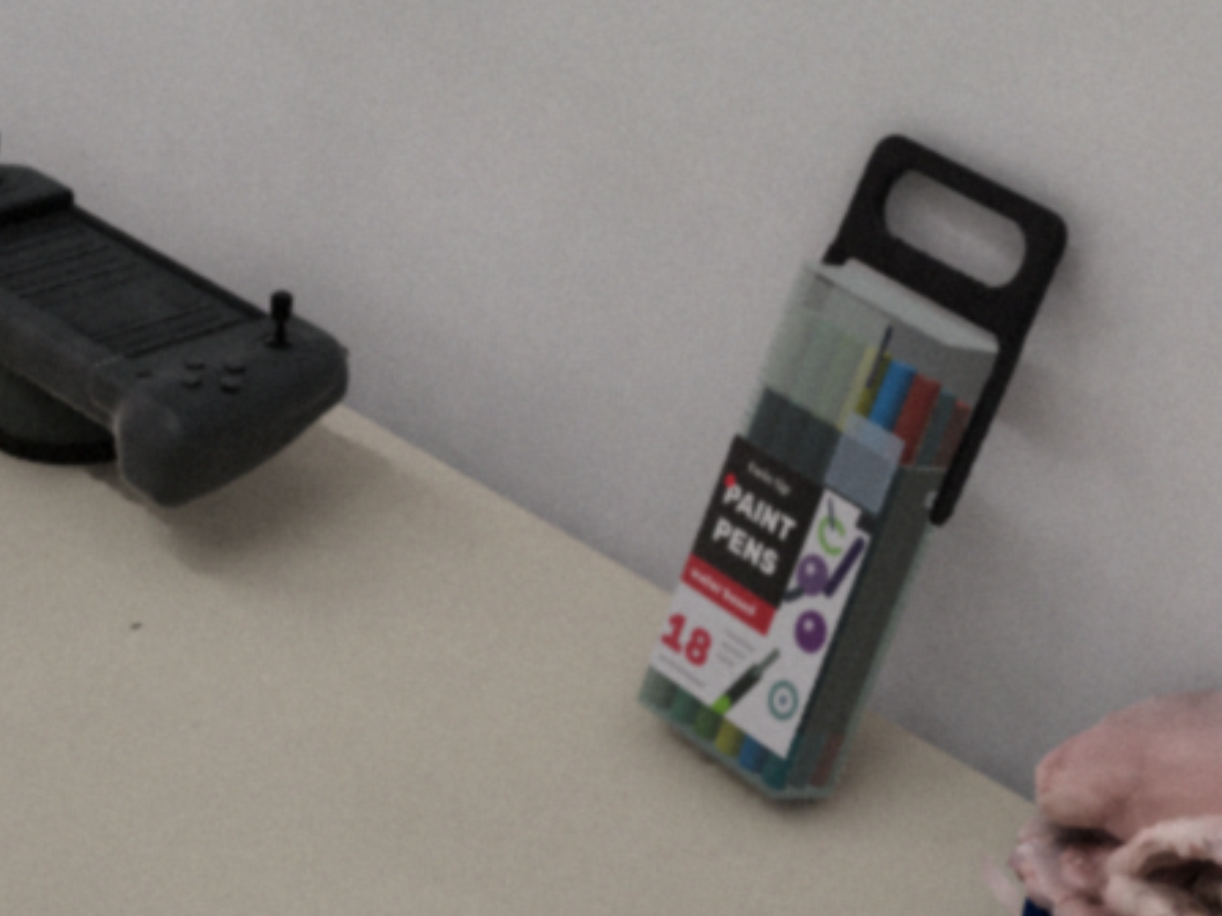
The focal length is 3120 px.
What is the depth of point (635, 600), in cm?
104.9
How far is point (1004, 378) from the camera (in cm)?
92.6
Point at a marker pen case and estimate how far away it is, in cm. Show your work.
Position in the image: (780, 616)
Opposite edges: (717, 759), (970, 169)
Size in pixels = √((970 - 717)² + (759 - 169)²) = 642 px
Actual size ≈ 19.5 cm
Depth = focal length · actual size / size in pixels = 3120 · 19.5 / 642 = 94.8 cm
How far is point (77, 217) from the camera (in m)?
1.138
